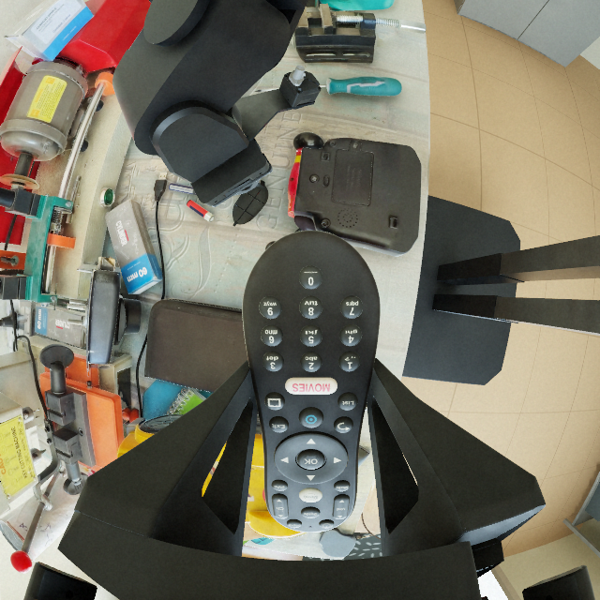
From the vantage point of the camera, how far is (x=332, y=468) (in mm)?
107

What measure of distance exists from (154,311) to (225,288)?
9.6cm

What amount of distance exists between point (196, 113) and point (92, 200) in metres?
0.292

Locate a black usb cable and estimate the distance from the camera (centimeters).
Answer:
(162, 180), 35.6 centimeters

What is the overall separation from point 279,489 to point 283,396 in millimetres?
50

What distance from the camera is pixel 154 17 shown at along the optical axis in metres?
0.086

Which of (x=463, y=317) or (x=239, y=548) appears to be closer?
(x=239, y=548)

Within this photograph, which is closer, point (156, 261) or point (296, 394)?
point (296, 394)

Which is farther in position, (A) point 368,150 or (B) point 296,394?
(A) point 368,150

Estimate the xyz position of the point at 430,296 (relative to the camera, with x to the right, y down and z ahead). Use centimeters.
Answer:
(42.0, -1.1, 88.8)

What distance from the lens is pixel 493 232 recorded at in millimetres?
872

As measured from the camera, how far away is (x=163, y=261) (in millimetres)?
362

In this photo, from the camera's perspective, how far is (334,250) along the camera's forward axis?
0.292 feet

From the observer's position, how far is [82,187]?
317 millimetres

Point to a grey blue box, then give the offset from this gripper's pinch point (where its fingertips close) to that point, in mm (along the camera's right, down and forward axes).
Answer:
[129,247], offset (-227, -97, 228)

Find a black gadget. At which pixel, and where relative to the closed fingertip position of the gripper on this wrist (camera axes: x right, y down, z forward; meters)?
[348, 172], offset (0.050, -0.172, 0.198)

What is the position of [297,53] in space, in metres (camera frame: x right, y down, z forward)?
(-0.004, -0.381, 0.347)

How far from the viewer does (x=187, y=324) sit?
336 mm

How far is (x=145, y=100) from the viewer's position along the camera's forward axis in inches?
4.51

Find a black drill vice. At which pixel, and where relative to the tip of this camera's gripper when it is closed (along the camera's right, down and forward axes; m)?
[353,31], offset (0.077, -0.434, 0.201)

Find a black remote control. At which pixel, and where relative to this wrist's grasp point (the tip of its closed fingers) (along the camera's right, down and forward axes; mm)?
(314, 320), offset (0, -21, -17)

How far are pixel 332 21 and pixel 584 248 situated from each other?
0.507 metres
